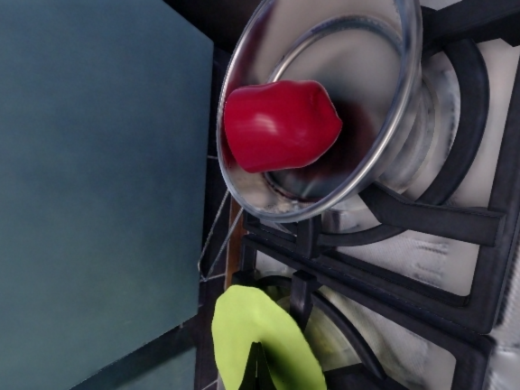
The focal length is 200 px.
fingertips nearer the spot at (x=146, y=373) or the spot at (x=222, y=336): The spot at (x=222, y=336)
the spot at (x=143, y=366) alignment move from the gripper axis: Left: 0.09 m, down: 0.03 m
